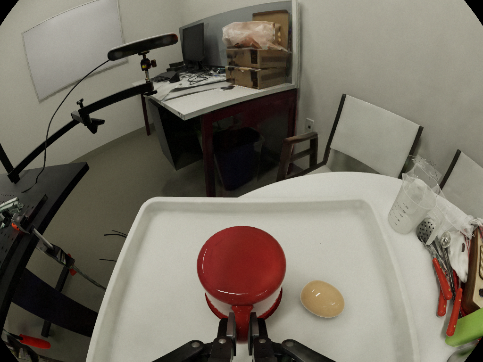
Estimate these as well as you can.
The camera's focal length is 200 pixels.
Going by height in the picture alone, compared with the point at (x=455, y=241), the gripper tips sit lower.
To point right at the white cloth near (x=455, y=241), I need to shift 43.8 centimetres to the right and 0.5 centimetres up.
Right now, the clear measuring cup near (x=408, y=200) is 31.2 centimetres from the gripper tips.
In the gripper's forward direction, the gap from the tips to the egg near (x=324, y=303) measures 4.6 centimetres.
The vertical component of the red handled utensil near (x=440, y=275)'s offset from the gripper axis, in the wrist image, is 3.8 centimetres down.
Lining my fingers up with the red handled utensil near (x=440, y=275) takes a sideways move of 34.3 centimetres to the right.
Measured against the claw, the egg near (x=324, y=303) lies right.
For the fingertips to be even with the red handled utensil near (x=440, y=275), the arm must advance 4.6 centimetres.
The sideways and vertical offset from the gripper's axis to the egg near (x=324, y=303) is 9.8 centimetres to the right and 2.0 centimetres down.
